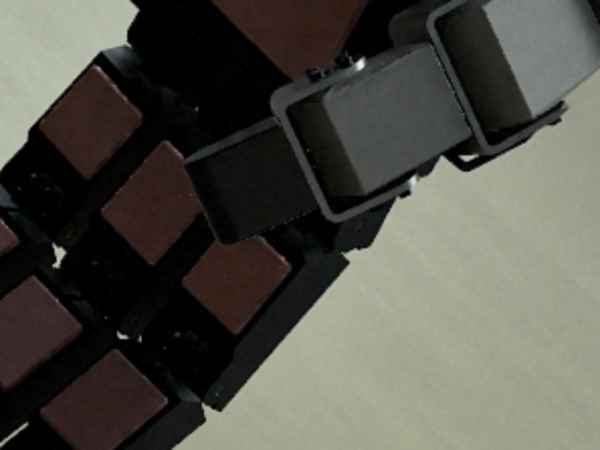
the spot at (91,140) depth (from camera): 138 cm
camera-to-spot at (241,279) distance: 136 cm
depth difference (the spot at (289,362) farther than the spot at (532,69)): 165 cm
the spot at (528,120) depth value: 123 cm
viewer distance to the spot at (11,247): 138 cm
